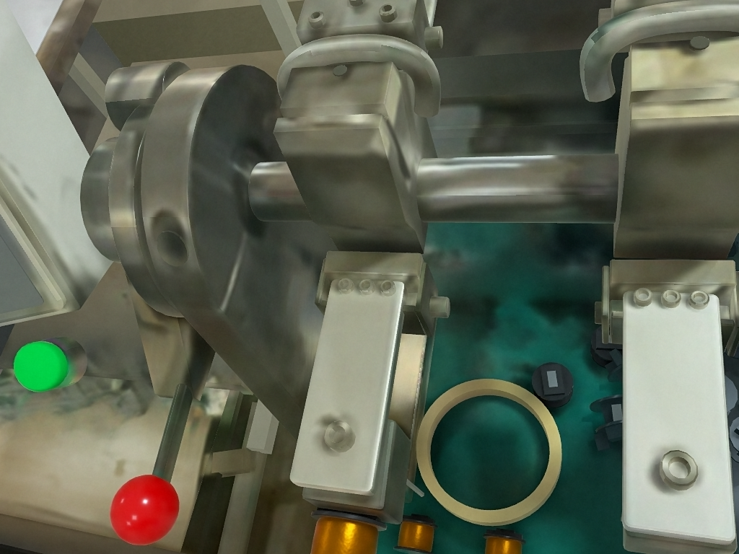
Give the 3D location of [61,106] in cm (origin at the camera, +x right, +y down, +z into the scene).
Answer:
(-15.8, -8.8, 33.6)

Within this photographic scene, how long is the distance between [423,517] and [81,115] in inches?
63.03

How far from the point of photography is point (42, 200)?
1.009ft

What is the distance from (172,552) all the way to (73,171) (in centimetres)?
90.8

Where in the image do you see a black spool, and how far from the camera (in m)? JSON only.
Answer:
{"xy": [555, 393], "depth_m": 0.464}

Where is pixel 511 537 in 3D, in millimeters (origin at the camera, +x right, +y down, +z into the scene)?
(91, 167, 422)

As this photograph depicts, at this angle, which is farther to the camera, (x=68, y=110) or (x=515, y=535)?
(x=68, y=110)

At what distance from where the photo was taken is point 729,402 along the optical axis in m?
0.431

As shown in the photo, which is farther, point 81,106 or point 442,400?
point 81,106

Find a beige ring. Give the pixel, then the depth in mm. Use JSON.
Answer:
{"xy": [498, 519], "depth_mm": 441}

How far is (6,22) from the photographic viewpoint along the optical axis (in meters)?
0.307

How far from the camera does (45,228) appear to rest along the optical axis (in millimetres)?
305

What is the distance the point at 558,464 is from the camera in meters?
0.448

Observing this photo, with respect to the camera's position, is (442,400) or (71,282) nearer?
(71,282)

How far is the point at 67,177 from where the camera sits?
0.329m

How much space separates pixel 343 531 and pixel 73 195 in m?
0.217

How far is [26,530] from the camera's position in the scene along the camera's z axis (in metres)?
1.020

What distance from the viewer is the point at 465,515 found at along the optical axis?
44.7 cm

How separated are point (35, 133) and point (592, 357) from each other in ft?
1.290
